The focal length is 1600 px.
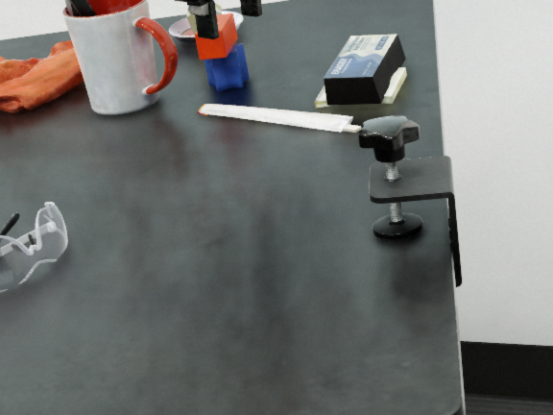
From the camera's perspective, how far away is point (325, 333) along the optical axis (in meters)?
1.16

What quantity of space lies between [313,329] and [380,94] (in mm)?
446

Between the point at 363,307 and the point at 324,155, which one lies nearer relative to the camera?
the point at 363,307

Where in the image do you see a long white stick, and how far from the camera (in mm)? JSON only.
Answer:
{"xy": [315, 123], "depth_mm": 1545}

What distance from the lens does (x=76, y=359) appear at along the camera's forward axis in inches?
46.85

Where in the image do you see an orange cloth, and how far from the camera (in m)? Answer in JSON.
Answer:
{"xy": [42, 82], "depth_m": 1.752}

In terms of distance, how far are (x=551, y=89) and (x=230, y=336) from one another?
4.041 feet

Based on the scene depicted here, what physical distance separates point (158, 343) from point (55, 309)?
12.2 centimetres

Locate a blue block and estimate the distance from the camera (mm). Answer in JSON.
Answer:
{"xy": [218, 72], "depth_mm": 1683}

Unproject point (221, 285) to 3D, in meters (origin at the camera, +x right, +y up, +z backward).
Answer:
(-0.044, -0.062, -1.264)

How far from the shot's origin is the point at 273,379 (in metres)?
1.11

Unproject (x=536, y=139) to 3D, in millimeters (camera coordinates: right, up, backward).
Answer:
(382, 100, -2353)

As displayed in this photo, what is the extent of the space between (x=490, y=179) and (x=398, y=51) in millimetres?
798

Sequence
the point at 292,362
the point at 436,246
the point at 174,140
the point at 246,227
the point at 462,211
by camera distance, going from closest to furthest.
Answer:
1. the point at 292,362
2. the point at 436,246
3. the point at 246,227
4. the point at 174,140
5. the point at 462,211

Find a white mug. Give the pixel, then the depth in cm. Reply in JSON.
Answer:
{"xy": [124, 24], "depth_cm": 163.1}

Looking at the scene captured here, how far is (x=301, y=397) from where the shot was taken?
1086mm

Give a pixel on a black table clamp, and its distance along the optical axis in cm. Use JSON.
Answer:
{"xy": [427, 174], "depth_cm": 128.5}

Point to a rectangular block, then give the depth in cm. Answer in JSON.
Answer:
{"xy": [355, 82], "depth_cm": 155.6}

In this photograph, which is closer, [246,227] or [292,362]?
[292,362]

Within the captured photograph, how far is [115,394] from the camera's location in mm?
1132

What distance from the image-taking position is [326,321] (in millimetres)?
1180

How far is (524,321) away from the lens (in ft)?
8.21

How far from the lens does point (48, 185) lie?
1.52 m
